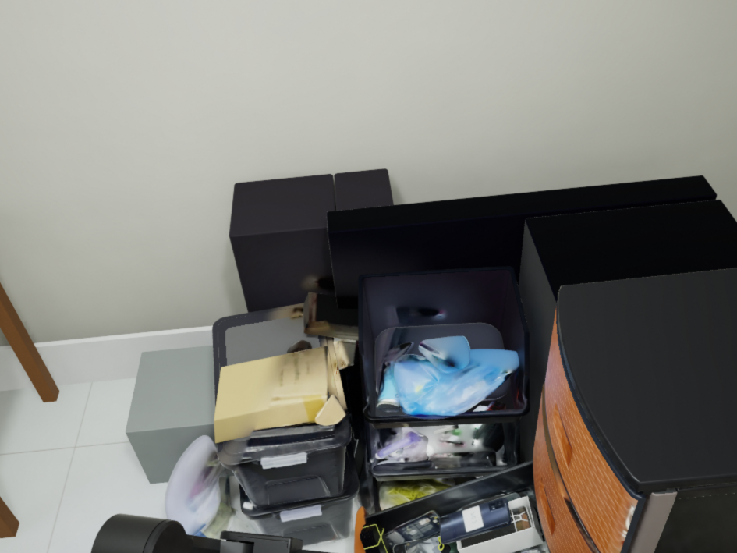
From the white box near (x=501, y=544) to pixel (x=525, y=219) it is 0.7m.
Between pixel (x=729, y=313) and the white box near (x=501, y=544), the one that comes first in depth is pixel (x=729, y=313).
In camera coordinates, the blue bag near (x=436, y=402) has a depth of 1.6m.
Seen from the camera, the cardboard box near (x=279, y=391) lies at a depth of 1.7m.
